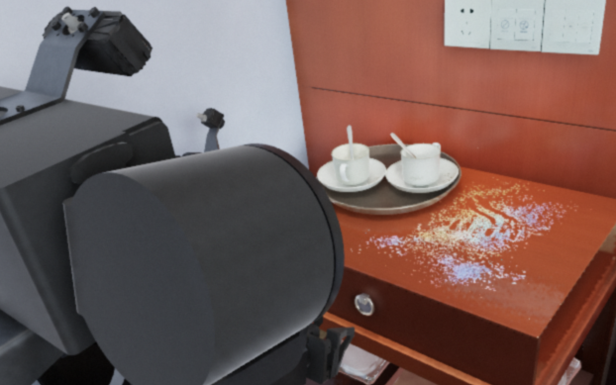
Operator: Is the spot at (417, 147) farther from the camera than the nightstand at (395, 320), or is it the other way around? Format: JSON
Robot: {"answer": "spot at (417, 147)"}
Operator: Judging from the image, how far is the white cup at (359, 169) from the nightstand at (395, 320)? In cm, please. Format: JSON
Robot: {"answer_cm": 32.2}
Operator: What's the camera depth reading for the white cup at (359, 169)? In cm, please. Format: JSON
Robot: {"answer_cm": 107.0}
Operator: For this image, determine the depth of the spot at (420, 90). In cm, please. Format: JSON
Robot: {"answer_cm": 113.7}
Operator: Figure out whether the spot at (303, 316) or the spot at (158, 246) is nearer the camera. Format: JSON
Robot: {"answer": "spot at (158, 246)"}
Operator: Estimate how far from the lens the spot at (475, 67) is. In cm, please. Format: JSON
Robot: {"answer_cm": 104.1}
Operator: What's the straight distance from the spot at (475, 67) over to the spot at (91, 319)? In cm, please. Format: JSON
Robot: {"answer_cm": 89.4}
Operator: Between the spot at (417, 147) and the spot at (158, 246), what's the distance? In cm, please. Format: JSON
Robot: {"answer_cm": 88.0}
